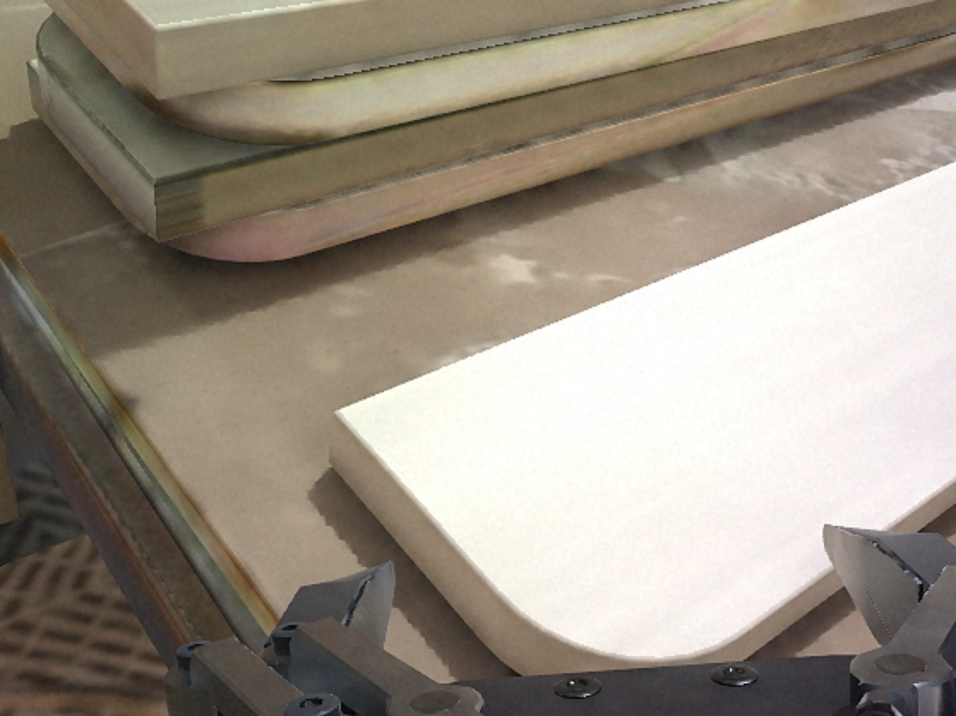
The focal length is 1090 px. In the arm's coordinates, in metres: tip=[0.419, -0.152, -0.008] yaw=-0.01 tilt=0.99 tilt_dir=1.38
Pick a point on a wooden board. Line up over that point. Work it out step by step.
Wooden board: at (209, 173)
Going straight down, the gripper lands at: (601, 563)
Gap right in the picture ≈ -0.097 m
Gap up in the picture ≈ 0.103 m
Picture right, in the arm's axes = (cos(yaw), sin(yaw)) = (cos(-0.01), sin(-0.01)) = (1.000, -0.010)
Picture up, in the arm's axes = (-sin(yaw), cos(yaw)) = (0.010, 1.000)
Move = gap right × picture right + gap up × picture up = -0.097 × (1.000, -0.010) + 0.103 × (0.010, 1.000) = (-0.096, 0.104) m
Goal = tip + move = (0.419, -0.152) + (-0.096, 0.104) = (0.323, -0.048) m
Distance to move = √((-0.096)² + 0.104²) = 0.142 m
Lined up before the move (within 0.02 m)? 0.142 ≥ 0.02, so no
